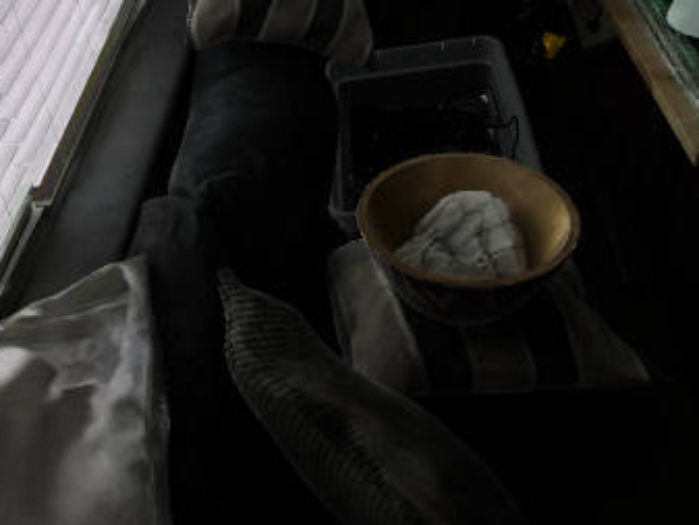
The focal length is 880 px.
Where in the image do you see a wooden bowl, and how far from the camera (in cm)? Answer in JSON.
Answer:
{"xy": [500, 297], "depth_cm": 121.2}

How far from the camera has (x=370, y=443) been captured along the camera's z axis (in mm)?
972

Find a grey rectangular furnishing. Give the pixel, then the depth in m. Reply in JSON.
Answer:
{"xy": [88, 501], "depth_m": 0.899}

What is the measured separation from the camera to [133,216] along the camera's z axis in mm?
1358

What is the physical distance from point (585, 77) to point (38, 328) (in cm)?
151.1

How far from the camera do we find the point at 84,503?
35.37 inches

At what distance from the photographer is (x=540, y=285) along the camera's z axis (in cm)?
123.2

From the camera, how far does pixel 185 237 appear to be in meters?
1.232

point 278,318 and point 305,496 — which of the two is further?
point 305,496

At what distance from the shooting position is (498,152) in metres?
1.947

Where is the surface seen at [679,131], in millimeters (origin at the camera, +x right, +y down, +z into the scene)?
(530, -214, 1489)

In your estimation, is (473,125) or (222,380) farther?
(473,125)

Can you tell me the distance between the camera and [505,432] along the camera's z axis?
145.8 cm

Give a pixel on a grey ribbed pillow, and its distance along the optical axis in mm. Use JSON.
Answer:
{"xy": [359, 436], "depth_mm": 975}

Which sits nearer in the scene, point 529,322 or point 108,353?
point 108,353

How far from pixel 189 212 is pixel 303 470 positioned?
432mm

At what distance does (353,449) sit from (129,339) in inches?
12.01

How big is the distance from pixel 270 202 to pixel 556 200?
455 millimetres

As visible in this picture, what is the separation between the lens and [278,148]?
1530 mm

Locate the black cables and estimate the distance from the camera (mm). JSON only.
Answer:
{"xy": [459, 129], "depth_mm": 1860}

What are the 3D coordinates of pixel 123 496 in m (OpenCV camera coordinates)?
(-0.233, 0.240, 0.907)
